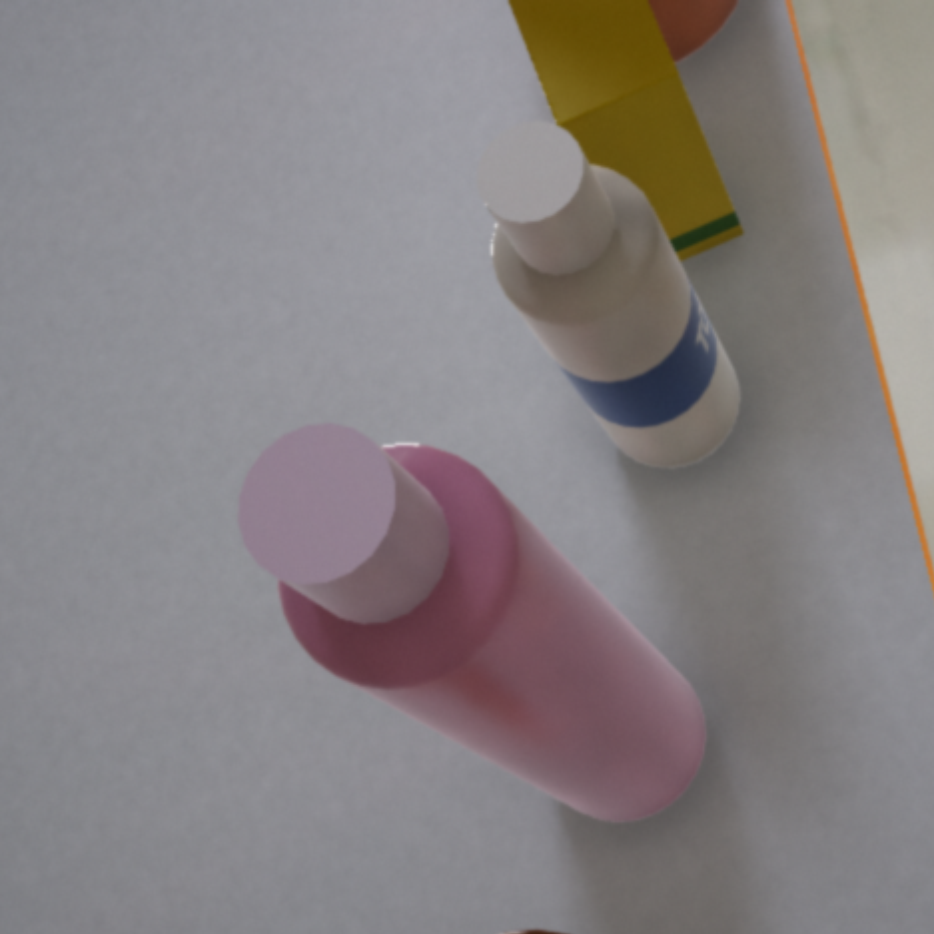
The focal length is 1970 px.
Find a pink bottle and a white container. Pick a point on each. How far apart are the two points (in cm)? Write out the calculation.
Pink bottle: pixel (625, 713), depth ~ 30.2 cm
White container: pixel (651, 350), depth ~ 32.2 cm
Gap across the image ~ 5.7 cm
Depth gap = 32.2 - 30.2 = 2.0 cm
Straight-line distance = sqrt(gap across the image**2 + depth gap**2) = sqrt(5.7**2 + 2.0**2) = 6.0 cm
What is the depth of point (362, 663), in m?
0.239
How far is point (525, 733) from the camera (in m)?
0.276
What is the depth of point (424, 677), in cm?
23.9
